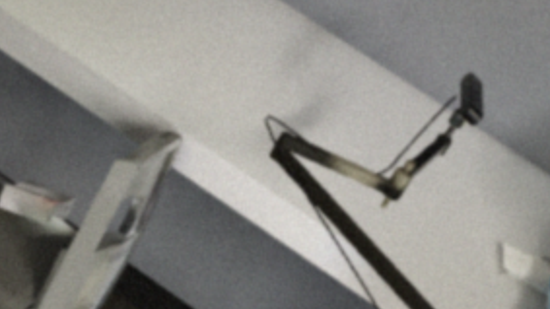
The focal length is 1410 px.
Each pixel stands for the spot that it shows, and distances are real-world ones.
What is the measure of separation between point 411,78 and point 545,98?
329 mm

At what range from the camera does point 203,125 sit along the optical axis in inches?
114.99

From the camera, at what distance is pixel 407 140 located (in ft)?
10.664

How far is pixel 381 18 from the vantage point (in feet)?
11.303

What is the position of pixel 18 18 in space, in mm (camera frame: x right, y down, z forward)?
(-539, -286, 2931)

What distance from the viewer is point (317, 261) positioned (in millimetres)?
2858

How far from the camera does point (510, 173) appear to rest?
334.3 cm

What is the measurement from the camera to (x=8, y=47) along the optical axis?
2.962 m

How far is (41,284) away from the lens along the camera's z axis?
9.410 ft

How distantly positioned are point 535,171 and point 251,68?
0.746 meters

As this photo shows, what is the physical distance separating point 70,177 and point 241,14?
890 millimetres

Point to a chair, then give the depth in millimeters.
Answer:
(0, 251), 2879 millimeters

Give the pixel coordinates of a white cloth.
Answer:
(543, 273)

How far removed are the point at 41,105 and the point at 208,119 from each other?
1.123m

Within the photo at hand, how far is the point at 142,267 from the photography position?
401.3 cm

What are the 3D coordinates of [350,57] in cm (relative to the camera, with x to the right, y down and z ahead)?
(18.5, -23.8, 345.6)
